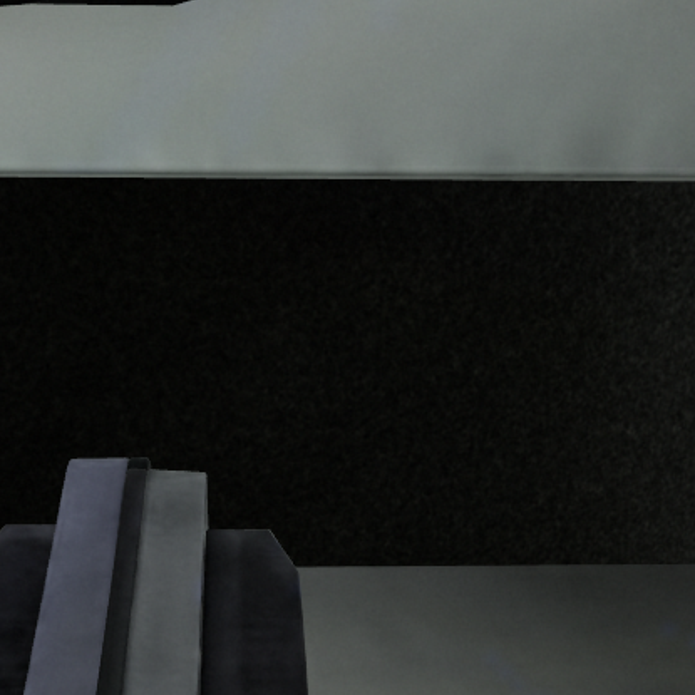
Operator: How do the spot at pixel (238, 34) and the spot at pixel (268, 518) compare, which is closer to the camera?
Robot: The spot at pixel (238, 34)
Operator: How much farther into the scene does the spot at pixel (437, 530) lie than the spot at pixel (573, 116) (millimetres)? Spell it out.
Robot: Eight hundred seventy millimetres
Operator: The spot at pixel (124, 677) — depth (millimetres)? Spell it out.
Robot: Sixty-six millimetres
Operator: What's the camera depth reading for the spot at pixel (72, 41) (millimetres)? Spell it out.
Robot: One hundred fifty-six millimetres
Operator: Is the spot at pixel (493, 570) more distant from the camera than 200 millimetres? Yes or no?
Robot: Yes
Operator: Let me check the distance from the spot at pixel (124, 677) to the spot at pixel (493, 570). (in millimetres) Spell it out.
Robot: Two hundred nineteen millimetres
